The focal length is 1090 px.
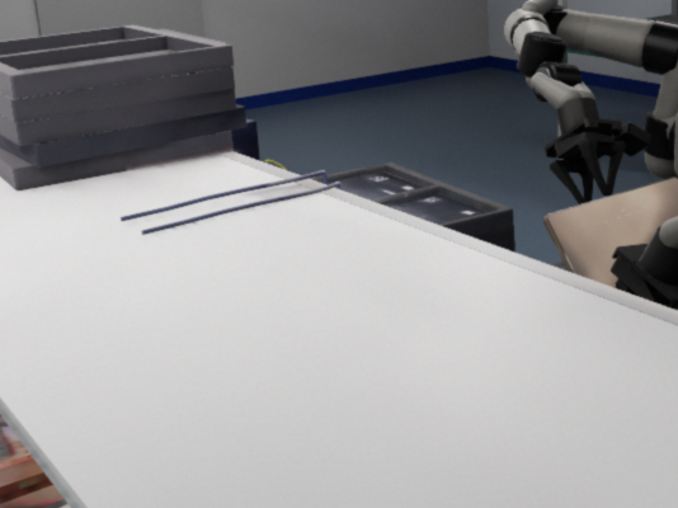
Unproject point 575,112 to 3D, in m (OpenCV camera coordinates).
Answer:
(0.330, -0.197, 1.506)

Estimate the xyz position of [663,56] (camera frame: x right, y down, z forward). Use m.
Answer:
(0.526, -0.320, 1.748)

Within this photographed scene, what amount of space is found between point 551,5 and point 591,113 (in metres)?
0.40

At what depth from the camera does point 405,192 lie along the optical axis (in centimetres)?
198.7

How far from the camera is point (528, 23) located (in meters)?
1.71

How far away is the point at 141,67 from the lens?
1.47 m

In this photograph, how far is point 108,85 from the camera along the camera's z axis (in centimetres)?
145.0

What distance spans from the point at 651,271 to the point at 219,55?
663mm

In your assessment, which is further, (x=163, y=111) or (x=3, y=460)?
(x=3, y=460)

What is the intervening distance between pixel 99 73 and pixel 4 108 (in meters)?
0.13

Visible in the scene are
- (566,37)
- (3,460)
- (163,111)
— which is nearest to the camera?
(163,111)

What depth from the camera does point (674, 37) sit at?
5.699 feet

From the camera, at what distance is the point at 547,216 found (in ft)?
4.63

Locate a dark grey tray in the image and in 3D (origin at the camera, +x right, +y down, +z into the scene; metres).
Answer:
(78, 125), at (-0.342, -0.169, 1.442)

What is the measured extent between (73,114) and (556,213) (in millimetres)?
645

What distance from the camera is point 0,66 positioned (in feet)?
4.85

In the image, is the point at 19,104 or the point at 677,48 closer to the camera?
the point at 19,104

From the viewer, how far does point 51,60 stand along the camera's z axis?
160.8 cm
